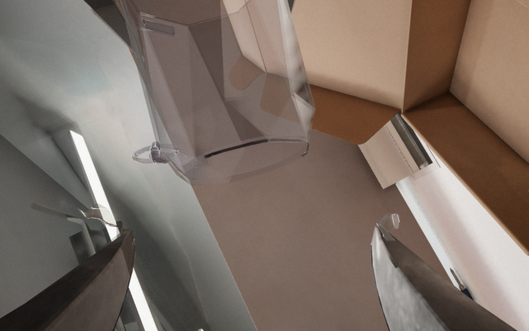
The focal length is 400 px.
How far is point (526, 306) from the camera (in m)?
0.506
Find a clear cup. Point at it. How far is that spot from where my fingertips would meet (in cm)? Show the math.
Where the fingertips would meet: at (252, 232), depth ≈ 14.6 cm
Clear cup: at (203, 93), depth ≈ 15.0 cm
Forward = object depth - fingertip depth = 15.0 - 14.6 = 0.4 cm
Right of the fingertips ≈ -1.9 cm
Down from the fingertips ≈ -5.2 cm
Distance = sqrt(forward^2 + right^2 + down^2) = sqrt(0.4^2 + (-1.9)^2 + (-5.2)^2) = 5.6 cm
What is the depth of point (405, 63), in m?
0.380
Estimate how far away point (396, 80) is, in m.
0.405
